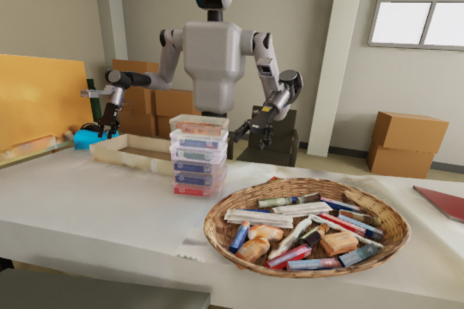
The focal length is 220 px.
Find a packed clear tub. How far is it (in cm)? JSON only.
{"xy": [204, 153], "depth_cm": 64.2}
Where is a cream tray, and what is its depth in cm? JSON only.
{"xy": [155, 153], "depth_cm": 103.1}
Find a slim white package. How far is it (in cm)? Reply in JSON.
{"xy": [276, 210], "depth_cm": 58.9}
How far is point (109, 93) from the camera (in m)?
0.915
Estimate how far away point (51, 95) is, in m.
0.926
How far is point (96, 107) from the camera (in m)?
1.206
